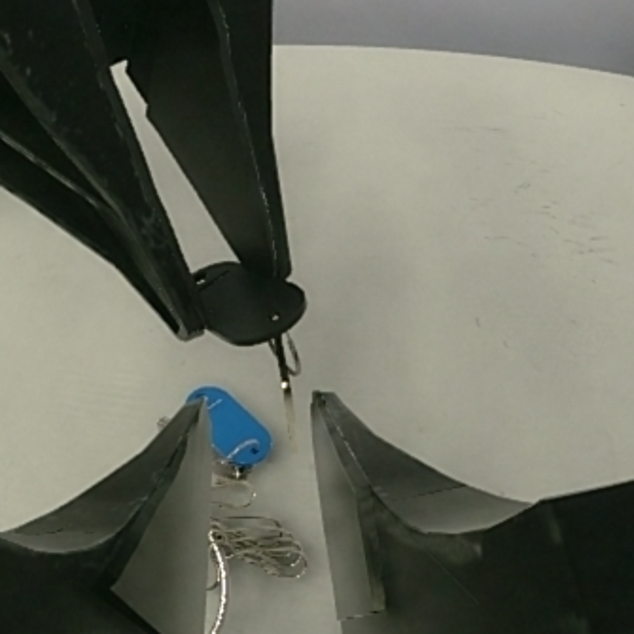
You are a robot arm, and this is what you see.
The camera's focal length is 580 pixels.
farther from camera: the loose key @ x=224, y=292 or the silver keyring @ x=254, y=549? The silver keyring
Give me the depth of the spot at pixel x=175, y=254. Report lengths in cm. About 12 cm
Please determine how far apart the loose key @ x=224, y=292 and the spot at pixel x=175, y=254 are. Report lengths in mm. About 30 mm
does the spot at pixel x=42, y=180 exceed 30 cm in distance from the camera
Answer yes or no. No
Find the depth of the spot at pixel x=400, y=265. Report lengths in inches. About 13 in
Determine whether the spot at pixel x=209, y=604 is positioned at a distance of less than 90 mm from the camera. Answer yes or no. No
